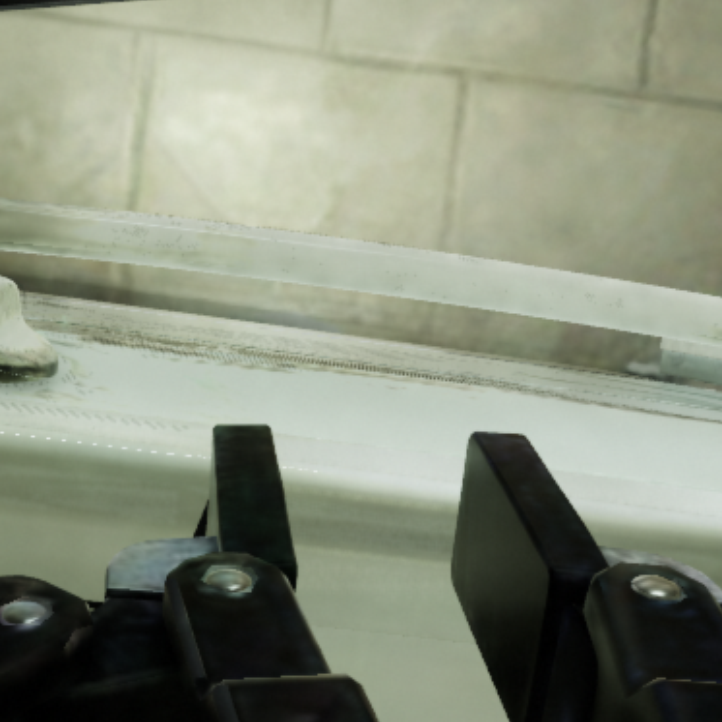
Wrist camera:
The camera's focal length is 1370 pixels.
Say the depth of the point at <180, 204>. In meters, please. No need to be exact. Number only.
1.3

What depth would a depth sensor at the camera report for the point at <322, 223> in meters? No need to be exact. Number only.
1.3

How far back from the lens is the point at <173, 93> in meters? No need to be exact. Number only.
1.3

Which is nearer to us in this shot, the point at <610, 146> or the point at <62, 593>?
point at <62, 593>

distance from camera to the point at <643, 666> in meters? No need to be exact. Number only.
0.1

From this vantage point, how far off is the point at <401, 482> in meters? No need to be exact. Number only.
0.4

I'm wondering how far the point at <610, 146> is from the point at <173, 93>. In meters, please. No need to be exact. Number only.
0.4

